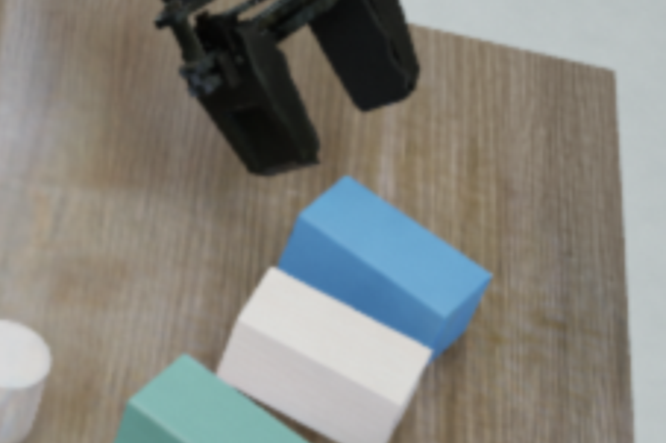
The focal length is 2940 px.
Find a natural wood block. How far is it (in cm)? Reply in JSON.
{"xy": [271, 362], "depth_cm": 95.2}
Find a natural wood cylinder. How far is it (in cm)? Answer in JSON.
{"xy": [10, 362], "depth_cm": 91.5}
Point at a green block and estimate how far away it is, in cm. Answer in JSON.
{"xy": [186, 418], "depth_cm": 87.2}
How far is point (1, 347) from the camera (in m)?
0.918
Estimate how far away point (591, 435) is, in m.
0.985
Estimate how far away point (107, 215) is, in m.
1.011
